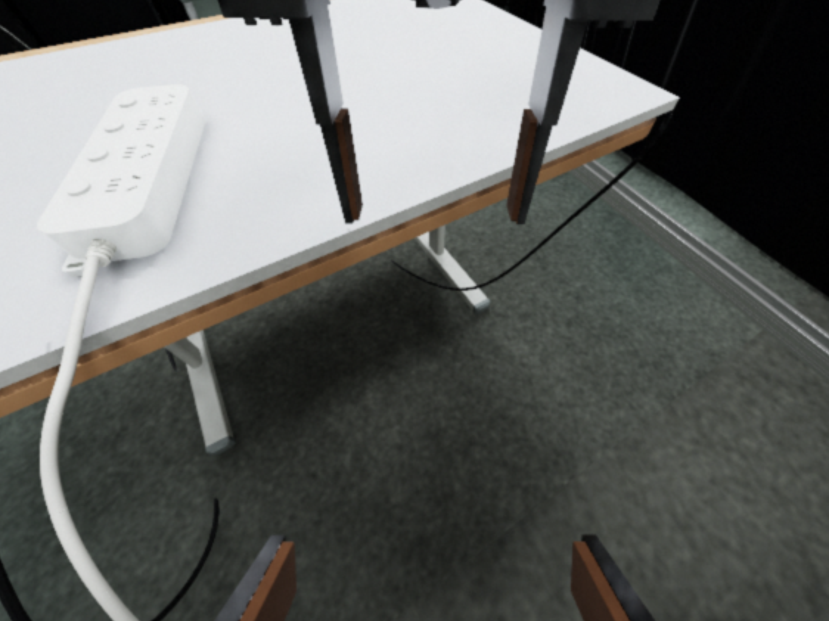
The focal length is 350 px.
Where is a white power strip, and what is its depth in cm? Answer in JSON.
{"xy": [124, 157], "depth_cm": 28.0}
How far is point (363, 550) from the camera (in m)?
0.690
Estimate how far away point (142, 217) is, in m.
0.245
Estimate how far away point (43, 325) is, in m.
0.228
